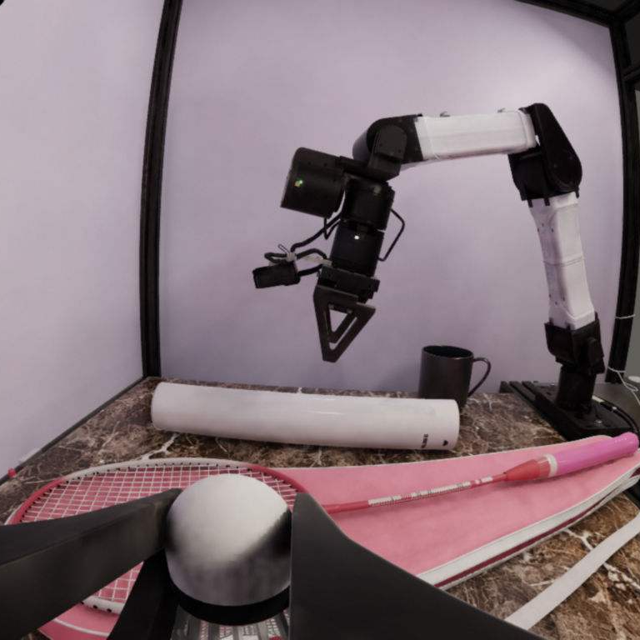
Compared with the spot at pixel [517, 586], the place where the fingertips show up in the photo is higher.
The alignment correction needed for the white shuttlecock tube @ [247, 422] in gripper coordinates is 0.07 metres to the left and 0.14 metres down.
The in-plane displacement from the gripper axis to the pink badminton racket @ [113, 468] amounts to 0.18 metres to the left and 0.14 metres down.
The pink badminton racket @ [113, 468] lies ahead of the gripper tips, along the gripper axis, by 0.26 metres.
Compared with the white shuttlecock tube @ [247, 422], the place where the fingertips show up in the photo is lower.
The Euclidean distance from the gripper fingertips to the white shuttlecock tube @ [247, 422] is 0.43 metres.
